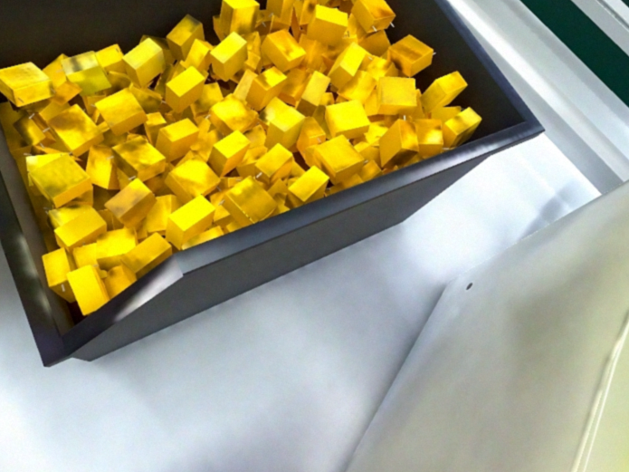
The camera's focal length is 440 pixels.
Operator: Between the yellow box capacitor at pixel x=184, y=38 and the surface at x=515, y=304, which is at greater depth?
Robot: the yellow box capacitor at pixel x=184, y=38
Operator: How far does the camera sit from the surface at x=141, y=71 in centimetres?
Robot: approx. 21.2 centimeters
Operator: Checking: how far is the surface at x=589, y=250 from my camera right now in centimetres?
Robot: approx. 16.4 centimeters
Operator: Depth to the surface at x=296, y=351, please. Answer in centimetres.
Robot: approx. 25.0 centimeters
